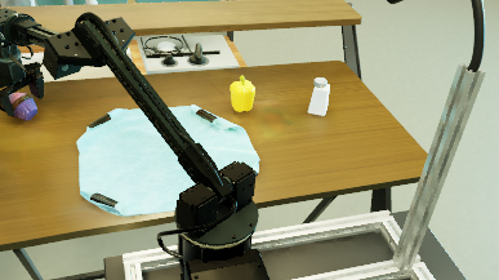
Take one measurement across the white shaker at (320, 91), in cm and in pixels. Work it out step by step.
Actual span ~ 7.3 cm
Edges: (316, 114), (323, 78)
Apparent span = sqrt((323 - 316)**2 + (114 - 78)**2) = 37 px
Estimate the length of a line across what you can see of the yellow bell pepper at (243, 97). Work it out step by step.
Actual span ~ 6.8 cm
Edges: (243, 76), (243, 110)
Apparent span = 110 - 76 = 34 px
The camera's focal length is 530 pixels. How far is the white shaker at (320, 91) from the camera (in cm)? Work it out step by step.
Depth = focal length * actual span / apparent span = 530 * 7.3 / 37 = 104.6 cm
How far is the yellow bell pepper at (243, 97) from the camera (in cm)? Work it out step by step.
Depth = focal length * actual span / apparent span = 530 * 6.8 / 34 = 106.0 cm
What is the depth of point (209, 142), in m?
0.949
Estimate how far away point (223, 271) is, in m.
0.598
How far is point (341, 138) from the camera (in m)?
1.004
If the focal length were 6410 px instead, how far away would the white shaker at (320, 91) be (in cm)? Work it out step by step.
Depth = focal length * actual span / apparent span = 6410 * 7.3 / 37 = 1264.7 cm
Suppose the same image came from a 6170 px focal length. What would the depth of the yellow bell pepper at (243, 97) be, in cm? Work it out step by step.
Depth = focal length * actual span / apparent span = 6170 * 6.8 / 34 = 1234.0 cm
